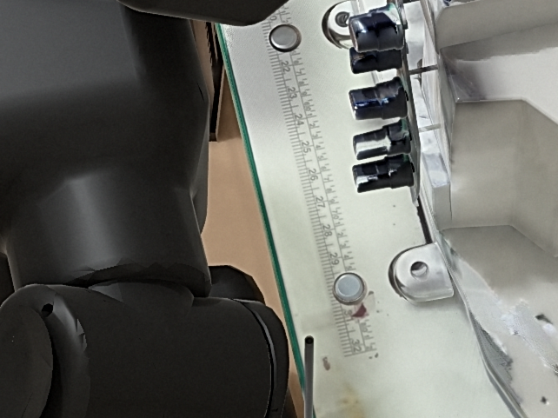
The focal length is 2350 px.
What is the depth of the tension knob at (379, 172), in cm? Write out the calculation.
Actual size ≈ 4.6 cm
Endpoints: (352, 176), (414, 169)
Size in the image = √((414 - 352)² + (176 - 169)²) = 62 px
Depth = focal length · actual size / size in the image = 2350 · 4.6 / 62 = 174.4 cm
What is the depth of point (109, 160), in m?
1.194
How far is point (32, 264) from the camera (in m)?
1.186
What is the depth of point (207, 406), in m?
1.174
